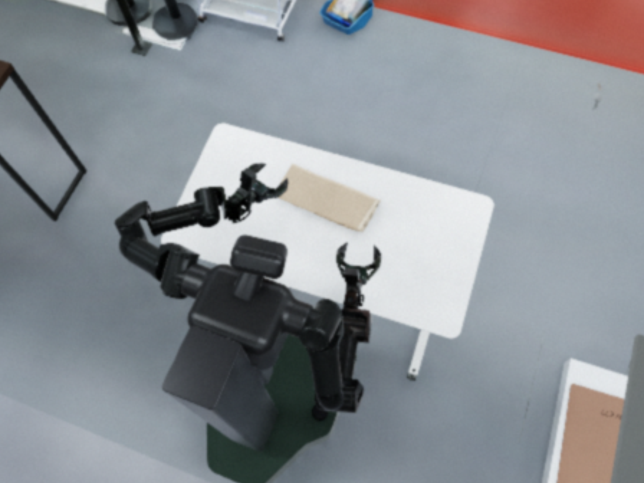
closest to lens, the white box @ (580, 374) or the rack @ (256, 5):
white box
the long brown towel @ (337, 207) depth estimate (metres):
2.47
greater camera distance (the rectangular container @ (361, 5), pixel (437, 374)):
rectangular container @ (361, 5)
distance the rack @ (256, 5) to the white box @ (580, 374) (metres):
2.75
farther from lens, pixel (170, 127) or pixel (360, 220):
pixel (170, 127)
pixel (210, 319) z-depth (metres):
1.73
